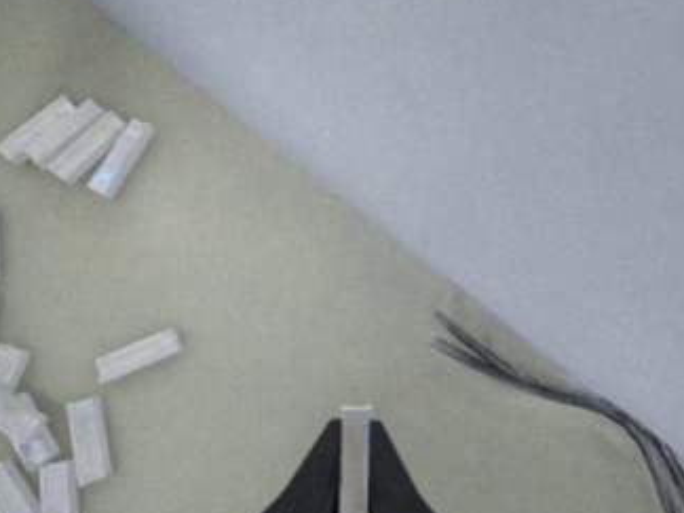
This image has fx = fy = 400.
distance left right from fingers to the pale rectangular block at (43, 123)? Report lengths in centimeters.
12 centimeters to the left
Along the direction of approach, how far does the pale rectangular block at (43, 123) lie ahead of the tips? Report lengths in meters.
~0.08 meters
